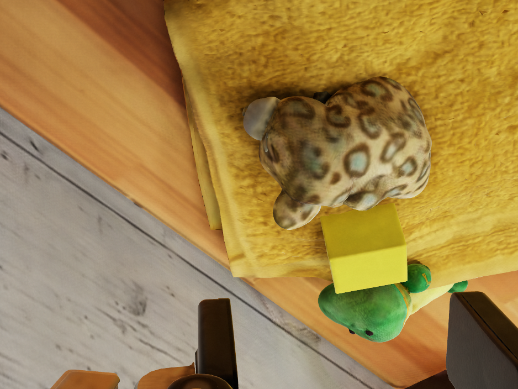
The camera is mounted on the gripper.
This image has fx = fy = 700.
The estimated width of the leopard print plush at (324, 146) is 5.6 cm.
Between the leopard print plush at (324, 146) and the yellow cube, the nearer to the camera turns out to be the leopard print plush.
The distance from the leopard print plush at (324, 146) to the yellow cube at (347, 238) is 5.6 cm.
